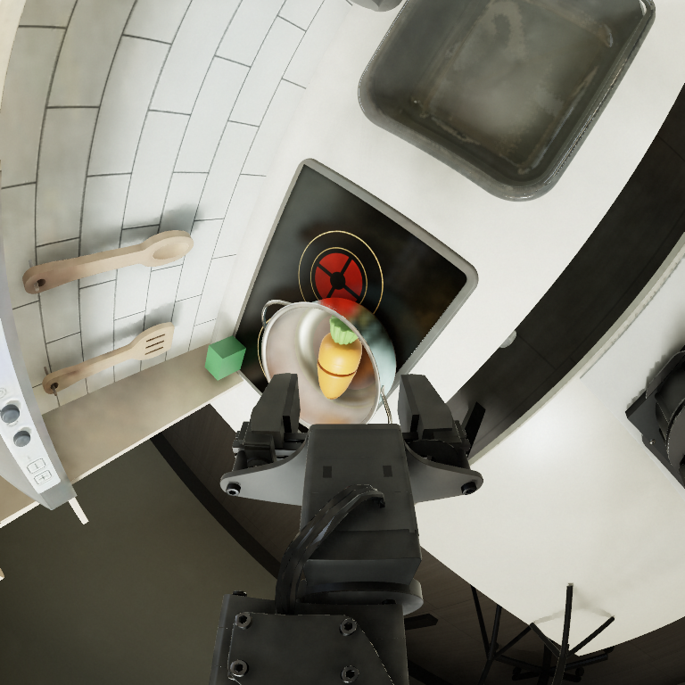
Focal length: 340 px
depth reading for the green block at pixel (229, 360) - 39.1cm
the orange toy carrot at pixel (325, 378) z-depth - 30.0cm
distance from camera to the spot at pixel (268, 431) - 12.7cm
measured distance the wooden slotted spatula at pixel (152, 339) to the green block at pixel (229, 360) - 10.1cm
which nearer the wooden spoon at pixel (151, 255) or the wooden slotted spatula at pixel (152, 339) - the wooden spoon
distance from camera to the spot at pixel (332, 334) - 28.6cm
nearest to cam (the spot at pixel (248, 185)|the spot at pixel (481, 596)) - the spot at pixel (248, 185)
